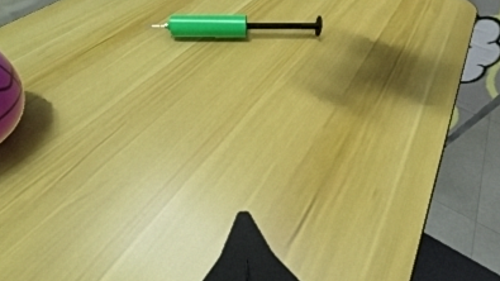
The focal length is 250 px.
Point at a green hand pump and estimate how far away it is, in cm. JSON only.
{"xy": [196, 24], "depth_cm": 35.4}
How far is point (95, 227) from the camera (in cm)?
21.8
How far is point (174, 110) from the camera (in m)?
0.29
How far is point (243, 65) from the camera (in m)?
0.34
